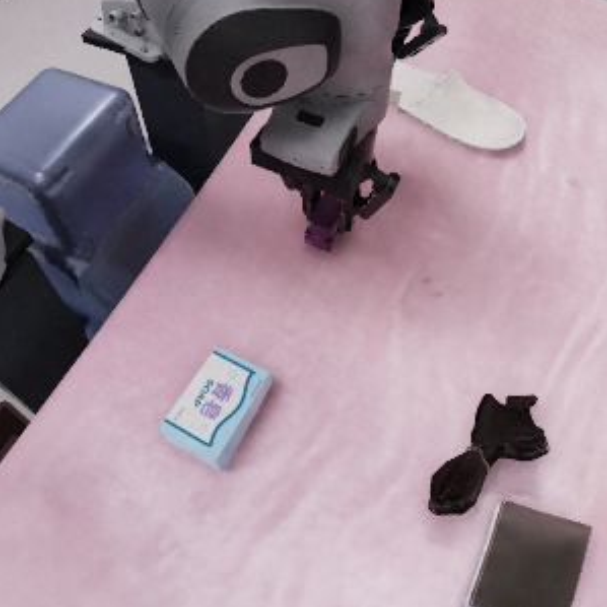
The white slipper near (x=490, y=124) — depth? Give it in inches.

about 28.5 inches

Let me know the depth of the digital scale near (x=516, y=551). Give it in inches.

about 19.3 inches

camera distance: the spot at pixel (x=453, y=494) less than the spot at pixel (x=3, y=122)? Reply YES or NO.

YES

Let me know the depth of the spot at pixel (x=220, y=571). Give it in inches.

about 19.4 inches

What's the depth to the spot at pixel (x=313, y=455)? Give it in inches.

about 21.5 inches

